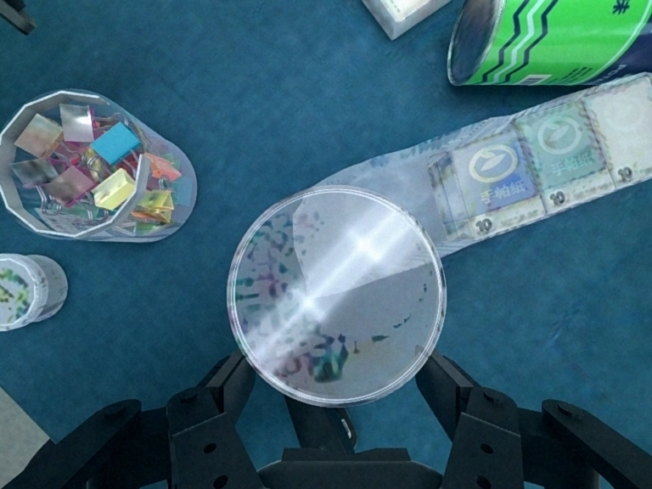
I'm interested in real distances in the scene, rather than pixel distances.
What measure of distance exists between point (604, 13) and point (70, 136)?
1.168 ft

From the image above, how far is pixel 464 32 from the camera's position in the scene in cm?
18.5

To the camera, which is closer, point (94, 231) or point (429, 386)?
point (429, 386)

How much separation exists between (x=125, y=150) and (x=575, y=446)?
0.25 metres

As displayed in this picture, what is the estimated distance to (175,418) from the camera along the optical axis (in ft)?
0.21

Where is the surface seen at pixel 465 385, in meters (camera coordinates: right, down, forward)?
(0.050, 0.051, 0.081)

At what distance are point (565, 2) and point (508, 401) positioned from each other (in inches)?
9.29

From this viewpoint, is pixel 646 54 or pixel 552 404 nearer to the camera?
pixel 552 404

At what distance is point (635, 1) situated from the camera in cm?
14.4

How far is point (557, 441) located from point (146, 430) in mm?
117

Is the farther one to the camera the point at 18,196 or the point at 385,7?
the point at 385,7

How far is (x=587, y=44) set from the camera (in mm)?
155

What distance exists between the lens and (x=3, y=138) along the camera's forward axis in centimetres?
14.5

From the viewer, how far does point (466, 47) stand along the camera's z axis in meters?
0.18

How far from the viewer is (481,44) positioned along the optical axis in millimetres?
165

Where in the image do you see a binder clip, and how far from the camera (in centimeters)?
[120, 139], 15.1 centimeters

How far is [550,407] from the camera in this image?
69mm

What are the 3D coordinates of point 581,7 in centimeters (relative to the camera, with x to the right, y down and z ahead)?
(16.4, -15.2, 14.5)
